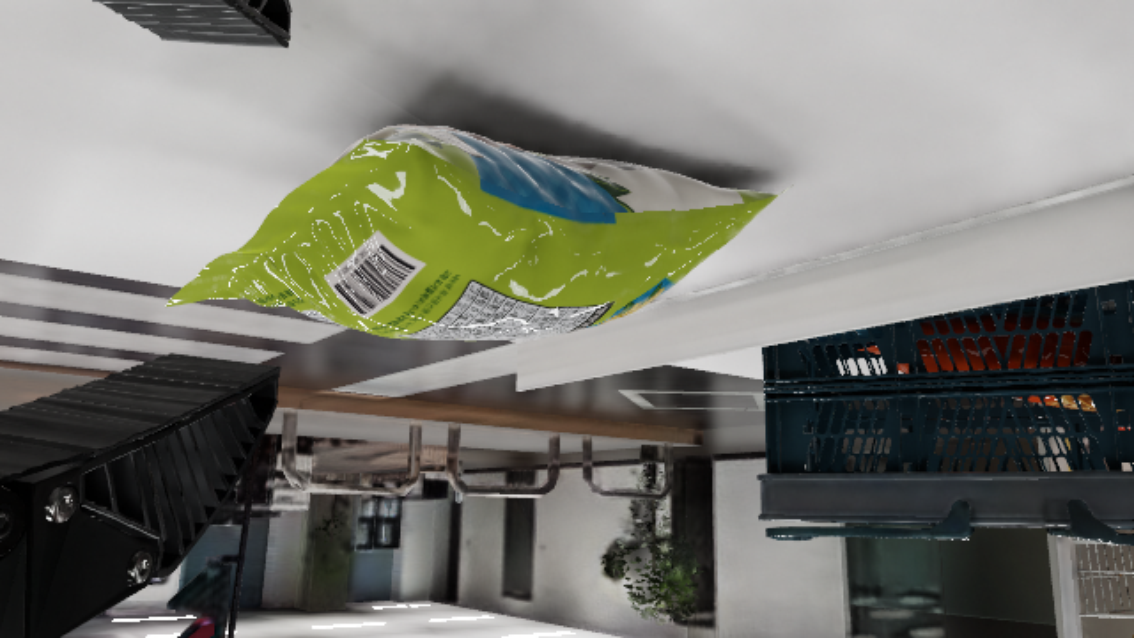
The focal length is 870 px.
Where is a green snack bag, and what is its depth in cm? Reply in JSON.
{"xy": [456, 224], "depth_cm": 28.0}
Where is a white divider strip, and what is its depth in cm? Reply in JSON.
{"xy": [971, 270], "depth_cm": 45.3}
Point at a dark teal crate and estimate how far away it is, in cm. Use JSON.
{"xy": [1099, 497], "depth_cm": 49.1}
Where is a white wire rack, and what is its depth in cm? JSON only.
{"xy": [1069, 564], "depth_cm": 118.9}
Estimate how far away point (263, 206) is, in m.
0.452
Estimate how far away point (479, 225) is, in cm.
28.4
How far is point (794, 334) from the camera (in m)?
0.540
